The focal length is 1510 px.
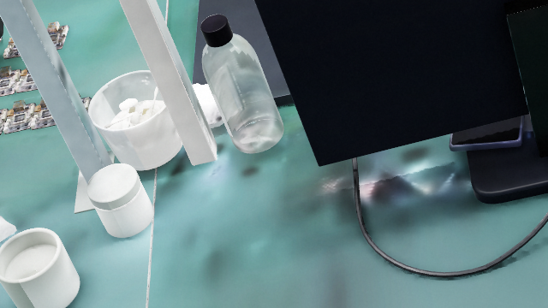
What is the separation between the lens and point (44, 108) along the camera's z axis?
200.3cm

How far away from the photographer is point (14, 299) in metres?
1.707

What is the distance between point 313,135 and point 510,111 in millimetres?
216

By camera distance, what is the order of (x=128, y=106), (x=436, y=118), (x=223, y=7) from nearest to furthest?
(x=436, y=118) → (x=128, y=106) → (x=223, y=7)

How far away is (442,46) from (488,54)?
0.052m

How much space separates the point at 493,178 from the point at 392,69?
0.175 meters

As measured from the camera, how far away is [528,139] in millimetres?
1681

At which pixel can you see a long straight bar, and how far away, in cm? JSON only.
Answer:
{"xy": [142, 17], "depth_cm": 168.2}

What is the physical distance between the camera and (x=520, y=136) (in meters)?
1.674

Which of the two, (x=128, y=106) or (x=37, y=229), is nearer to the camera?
(x=37, y=229)

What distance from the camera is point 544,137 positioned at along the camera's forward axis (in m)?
1.634

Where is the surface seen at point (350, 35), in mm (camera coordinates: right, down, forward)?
(79, -122, 1554)

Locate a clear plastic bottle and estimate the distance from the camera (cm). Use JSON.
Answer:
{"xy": [242, 74], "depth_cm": 173.9}

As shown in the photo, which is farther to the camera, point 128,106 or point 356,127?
point 128,106

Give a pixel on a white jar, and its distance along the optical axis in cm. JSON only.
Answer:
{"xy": [123, 183], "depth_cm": 175.0}

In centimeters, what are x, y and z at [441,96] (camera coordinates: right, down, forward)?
(18.0, -6.2, 162.2)

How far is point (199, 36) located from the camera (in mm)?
1993

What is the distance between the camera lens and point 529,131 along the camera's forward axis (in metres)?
1.689

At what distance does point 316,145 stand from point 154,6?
0.240 metres

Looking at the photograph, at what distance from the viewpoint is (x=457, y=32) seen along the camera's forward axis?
1561 millimetres
